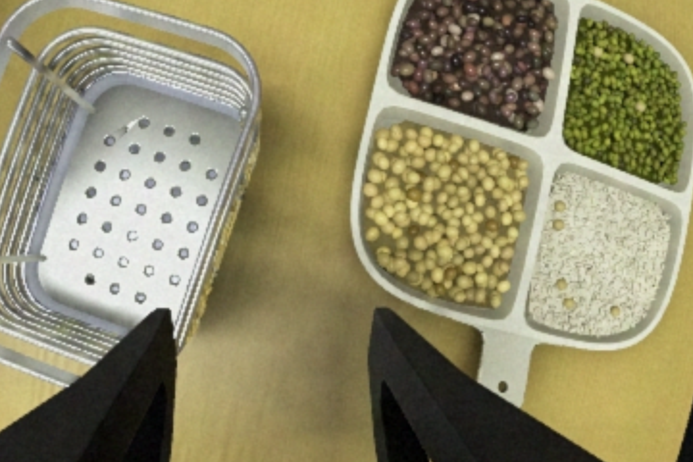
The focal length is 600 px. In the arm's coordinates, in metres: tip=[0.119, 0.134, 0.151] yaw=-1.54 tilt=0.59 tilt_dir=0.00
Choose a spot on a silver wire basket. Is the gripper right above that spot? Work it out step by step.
Silver wire basket: pixel (116, 237)
Where the gripper would land: (263, 287)
Gap right in the image: about -0.060 m
Gap up in the image: about 0.021 m
Image right, in the arm's axes = (cos(yaw), sin(yaw)) = (cos(-1.54), sin(-1.54)) = (0.031, -1.000)
Image up, in the arm's axes = (-sin(yaw), cos(yaw)) = (1.000, 0.031)
Move = gap right * image right + gap up * image up = -0.060 * (0.031, -1.000) + 0.021 * (1.000, 0.031) = (0.019, 0.061) m
Goal = tip + move = (0.119, 0.134) + (0.019, 0.061) = (0.138, 0.195) m
Distance to move = sqrt(0.019^2 + 0.061^2) = 0.064 m
Lined up (within 0.02 m)? 0.064 >= 0.02, so no
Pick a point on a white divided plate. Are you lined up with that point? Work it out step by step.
White divided plate: pixel (501, 341)
Where the gripper would land: (263, 287)
Gap right in the image: about 0.097 m
Gap up in the image: about -0.021 m
Image right, in the arm's axes = (cos(yaw), sin(yaw)) = (cos(-1.54), sin(-1.54)) = (0.031, -1.000)
Image up, in the arm's axes = (-sin(yaw), cos(yaw)) = (1.000, 0.031)
Move = gap right * image right + gap up * image up = 0.097 * (0.031, -1.000) + (-0.021) * (1.000, 0.031) = (-0.018, -0.098) m
Goal = tip + move = (0.119, 0.134) + (-0.018, -0.098) = (0.101, 0.036) m
Distance to move = sqrt((-0.018)^2 + (-0.098)^2) = 0.100 m
Lined up (within 0.02 m)? 0.100 >= 0.02, so no
